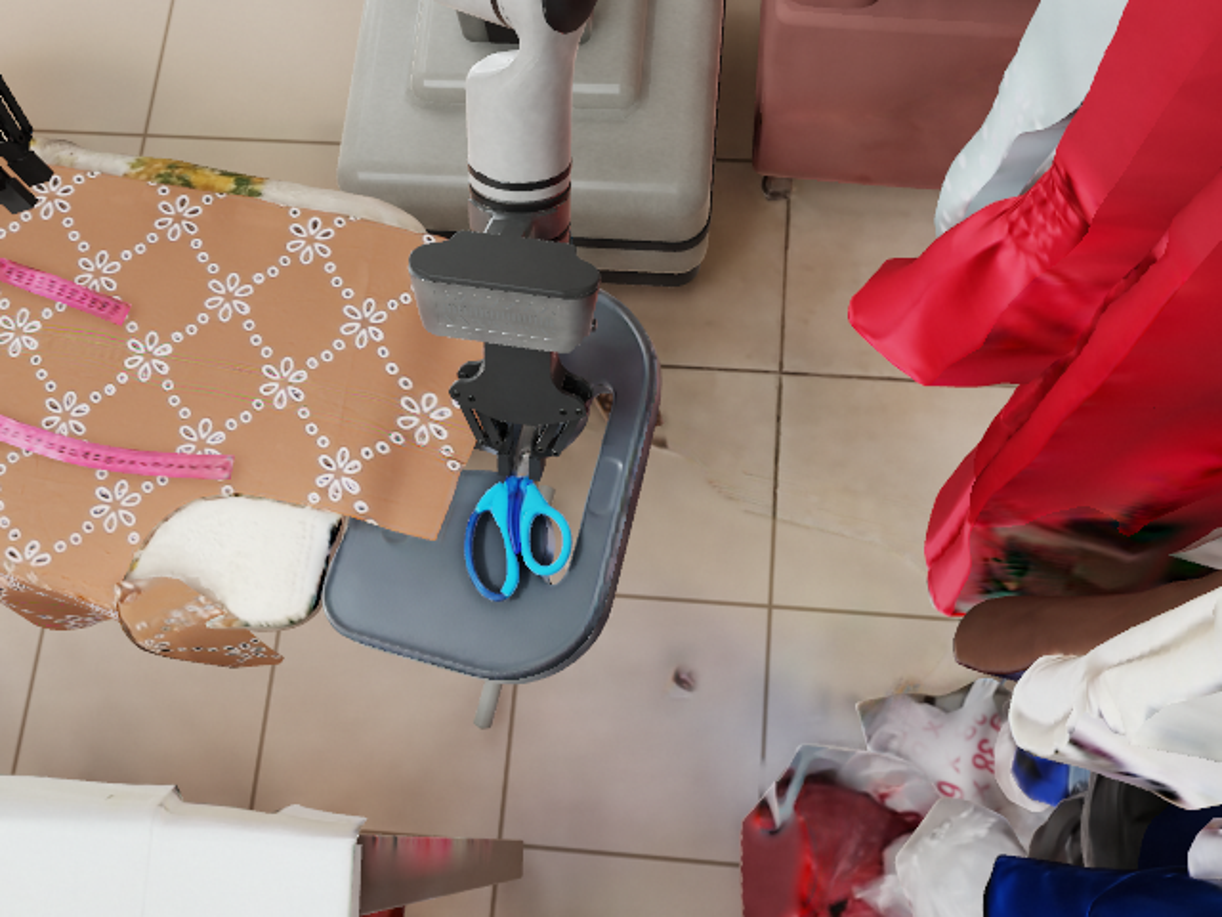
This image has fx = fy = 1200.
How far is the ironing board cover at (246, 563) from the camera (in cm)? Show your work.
Physical size ≈ 13.1 cm
Edges: (143, 541), (324, 581)
Size in pixels = √((324 − 143)² + (581 − 541)²) = 185 px
Distance from the camera = focal length × physical size / size in pixels = 1200 × 13.1 / 185 = 85.0 cm
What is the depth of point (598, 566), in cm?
81.4
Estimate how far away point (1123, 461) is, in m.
0.78
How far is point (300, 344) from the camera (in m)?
0.86
